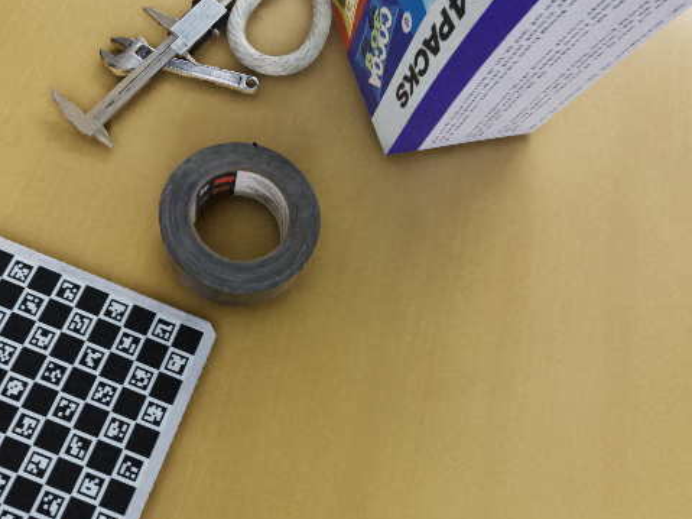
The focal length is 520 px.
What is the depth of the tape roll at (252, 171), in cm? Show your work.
True size ≈ 13.2 cm
Edges: (190, 290), (281, 154)
Size in pixels = √((281 - 190)² + (290 - 154)²) = 164 px
Depth = focal length × true size / size in pixels = 520 × 13.2 / 164 = 41.9 cm
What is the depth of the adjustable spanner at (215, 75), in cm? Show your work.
True size ≈ 8.6 cm
Edges: (167, 64), (258, 86)
Size in pixels = √((258 - 167)² + (86 - 64)²) = 94 px
Depth = focal length × true size / size in pixels = 520 × 8.6 / 94 = 47.6 cm
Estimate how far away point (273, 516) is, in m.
0.38
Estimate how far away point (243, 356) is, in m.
0.41
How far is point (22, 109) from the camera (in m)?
0.45
